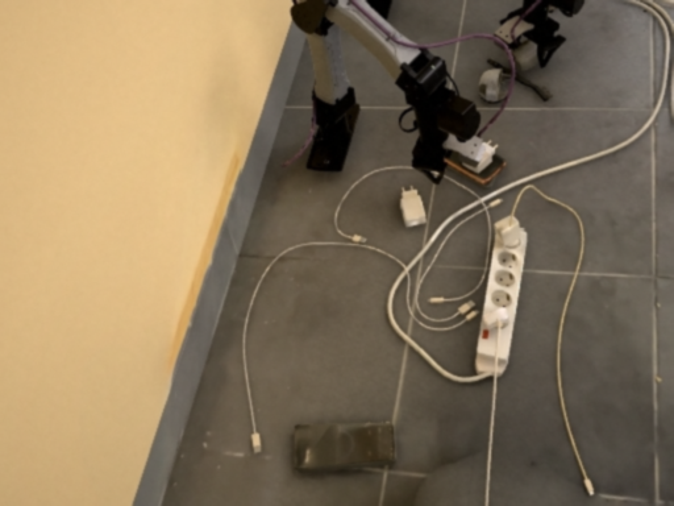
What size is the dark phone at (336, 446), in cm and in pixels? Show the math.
Actual span ≈ 17.7 cm
Edge pixels: (295, 449), (395, 444)
Span in the image = √((395 - 295)² + (449 - 444)²) = 100 px
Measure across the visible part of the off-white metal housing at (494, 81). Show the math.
Actual span ≈ 8.1 cm
Edge pixels: (494, 68), (494, 104)
Span in the image = 104 - 68 = 36 px
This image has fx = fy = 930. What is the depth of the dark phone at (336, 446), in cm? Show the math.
Depth = focal length · actual span / span in the image = 930 · 17.7 / 100 = 164.6 cm
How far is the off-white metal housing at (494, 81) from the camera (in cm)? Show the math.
Depth = focal length · actual span / span in the image = 930 · 8.1 / 36 = 209.2 cm
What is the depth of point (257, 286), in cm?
188.3
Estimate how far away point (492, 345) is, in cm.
166.4
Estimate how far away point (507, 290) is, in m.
1.733
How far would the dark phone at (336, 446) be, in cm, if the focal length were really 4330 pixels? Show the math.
Depth = focal length · actual span / span in the image = 4330 · 17.7 / 100 = 766.4 cm
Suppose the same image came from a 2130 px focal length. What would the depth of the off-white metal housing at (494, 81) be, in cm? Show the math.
Depth = focal length · actual span / span in the image = 2130 · 8.1 / 36 = 479.2 cm
